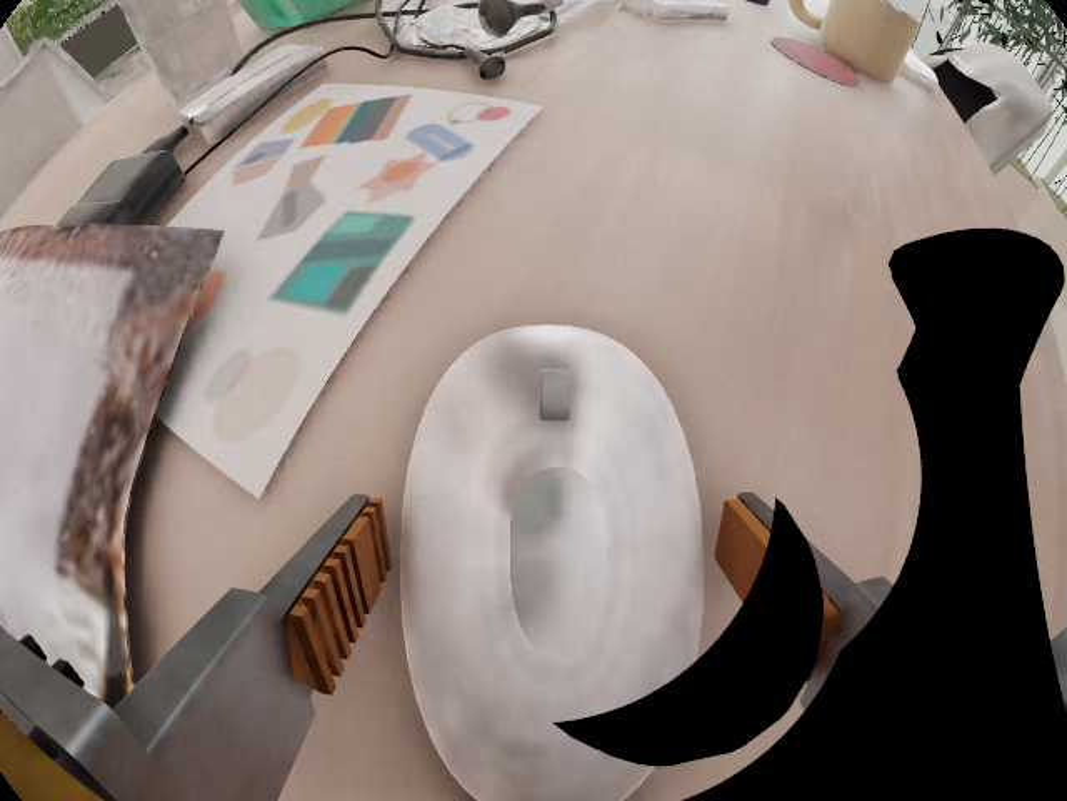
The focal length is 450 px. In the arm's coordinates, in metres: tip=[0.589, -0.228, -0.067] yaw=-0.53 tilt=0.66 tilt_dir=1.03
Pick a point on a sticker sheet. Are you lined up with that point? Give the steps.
Sticker sheet: at (279, 347)
Where the gripper would land if lowered vertically: (550, 548)
Error right in the image ≈ -0.090 m
Error up in the image ≈ 0.060 m
Image right, in the arm's axes = (cos(yaw), sin(yaw)) = (cos(-0.53), sin(-0.53)) = (0.863, -0.506)
Image up, in the arm's axes = (-sin(yaw), cos(yaw)) = (0.506, 0.863)
Move = error right · image right + error up · image up = -0.090 · (0.863, -0.506) + 0.060 · (0.506, 0.863) = (-0.047, 0.097) m
New position = tip + move = (0.589, -0.228) + (-0.047, 0.097) = (0.542, -0.131) m
Length of the move = √((-0.047)² + 0.097²) = 0.108 m
Lined up (within 0.02 m)? 0.108 ≥ 0.02, so no
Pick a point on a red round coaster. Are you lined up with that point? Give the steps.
Red round coaster: at (799, 54)
Where the gripper would land if lowered vertically: (550, 548)
Error right in the image ≈ 0.231 m
Error up in the image ≈ 0.373 m
Image right, in the arm's axes = (cos(yaw), sin(yaw)) = (cos(-0.53), sin(-0.53)) = (0.863, -0.506)
Image up, in the arm's axes = (-sin(yaw), cos(yaw)) = (0.506, 0.863)
Move = error right · image right + error up · image up = 0.231 · (0.863, -0.506) + 0.373 · (0.506, 0.863) = (0.388, 0.205) m
New position = tip + move = (0.589, -0.228) + (0.388, 0.205) = (0.977, -0.023) m
Length of the move = √(0.388² + 0.205²) = 0.439 m
Lined up (within 0.02 m)? 0.439 ≥ 0.02, so no
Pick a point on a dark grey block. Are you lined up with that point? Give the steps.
Dark grey block: at (132, 182)
Where the gripper would land if lowered vertically: (550, 548)
Error right in the image ≈ -0.218 m
Error up in the image ≈ 0.158 m
Image right, in the arm's axes = (cos(yaw), sin(yaw)) = (cos(-0.53), sin(-0.53)) = (0.863, -0.506)
Image up, in the arm's axes = (-sin(yaw), cos(yaw)) = (0.506, 0.863)
Move = error right · image right + error up · image up = -0.218 · (0.863, -0.506) + 0.158 · (0.506, 0.863) = (-0.108, 0.247) m
New position = tip + move = (0.589, -0.228) + (-0.108, 0.247) = (0.481, 0.019) m
Length of the move = √((-0.108)² + 0.247²) = 0.270 m
Lined up (within 0.02 m)? 0.270 ≥ 0.02, so no
